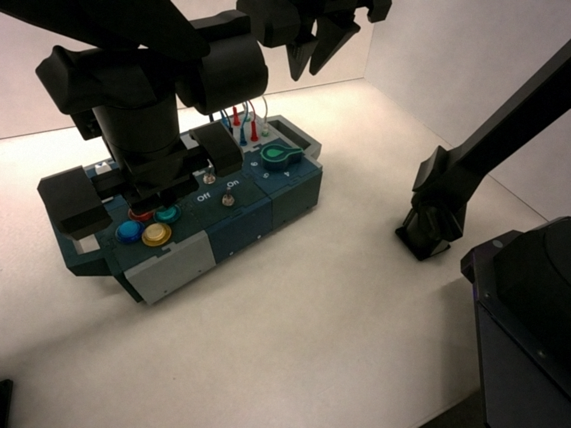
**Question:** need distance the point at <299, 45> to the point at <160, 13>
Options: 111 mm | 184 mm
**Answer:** 184 mm

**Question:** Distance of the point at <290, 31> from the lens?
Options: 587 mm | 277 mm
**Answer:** 277 mm

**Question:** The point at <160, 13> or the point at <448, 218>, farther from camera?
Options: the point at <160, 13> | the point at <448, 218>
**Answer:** the point at <448, 218>

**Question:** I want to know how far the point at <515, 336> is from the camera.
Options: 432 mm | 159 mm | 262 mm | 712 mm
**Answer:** 262 mm

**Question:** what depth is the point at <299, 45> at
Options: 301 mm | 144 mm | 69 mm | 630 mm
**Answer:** 301 mm

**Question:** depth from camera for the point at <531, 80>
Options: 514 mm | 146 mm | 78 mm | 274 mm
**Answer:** 274 mm

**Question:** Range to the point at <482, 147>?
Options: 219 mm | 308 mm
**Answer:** 308 mm

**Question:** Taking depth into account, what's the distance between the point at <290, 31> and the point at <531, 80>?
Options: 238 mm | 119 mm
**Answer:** 238 mm

